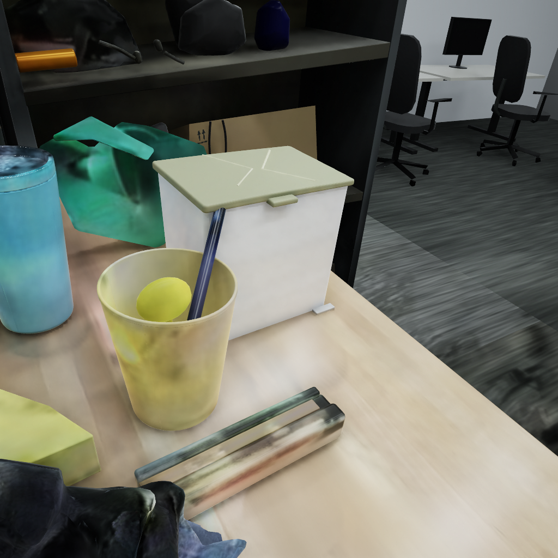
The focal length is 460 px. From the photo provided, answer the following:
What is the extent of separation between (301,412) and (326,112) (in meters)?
1.369

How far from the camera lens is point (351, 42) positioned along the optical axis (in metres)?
1.261

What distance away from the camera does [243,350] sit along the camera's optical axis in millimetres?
450

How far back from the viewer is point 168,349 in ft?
1.003

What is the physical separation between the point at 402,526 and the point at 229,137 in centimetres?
106.6

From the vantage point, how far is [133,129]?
20.00 inches

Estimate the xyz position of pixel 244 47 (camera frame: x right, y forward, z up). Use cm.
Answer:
(-9.1, 123.0, 61.8)

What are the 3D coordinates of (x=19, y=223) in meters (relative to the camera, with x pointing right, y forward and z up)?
(-0.213, 0.378, 0.045)

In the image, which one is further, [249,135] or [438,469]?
[249,135]

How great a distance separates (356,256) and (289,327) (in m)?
1.158

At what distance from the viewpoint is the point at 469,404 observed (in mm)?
415

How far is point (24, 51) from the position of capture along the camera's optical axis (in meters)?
0.959

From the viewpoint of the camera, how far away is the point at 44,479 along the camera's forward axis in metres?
0.223

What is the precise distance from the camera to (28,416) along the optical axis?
1.043 feet

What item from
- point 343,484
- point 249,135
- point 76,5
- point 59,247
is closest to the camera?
point 343,484

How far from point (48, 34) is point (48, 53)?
8.5 cm

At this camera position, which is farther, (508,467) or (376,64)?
(376,64)
